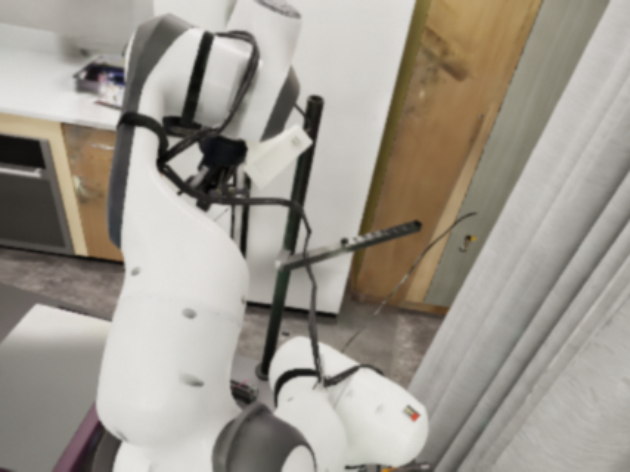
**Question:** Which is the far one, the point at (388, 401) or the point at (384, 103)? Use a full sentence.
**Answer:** Given the point at (388, 401) and the point at (384, 103), the farther one from the lens is the point at (384, 103).

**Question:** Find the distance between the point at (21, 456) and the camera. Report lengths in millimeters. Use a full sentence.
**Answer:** The camera is separated from the point at (21, 456) by 835 millimeters.

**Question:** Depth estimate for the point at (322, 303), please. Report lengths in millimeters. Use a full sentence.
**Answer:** Looking through the camera, the point at (322, 303) is about 2391 millimeters away.

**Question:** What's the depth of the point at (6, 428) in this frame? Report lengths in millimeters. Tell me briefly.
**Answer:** The depth of the point at (6, 428) is 867 millimeters.

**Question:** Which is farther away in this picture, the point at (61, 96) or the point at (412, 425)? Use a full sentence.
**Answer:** Between the point at (61, 96) and the point at (412, 425), the one lying at greater depth is the point at (61, 96).

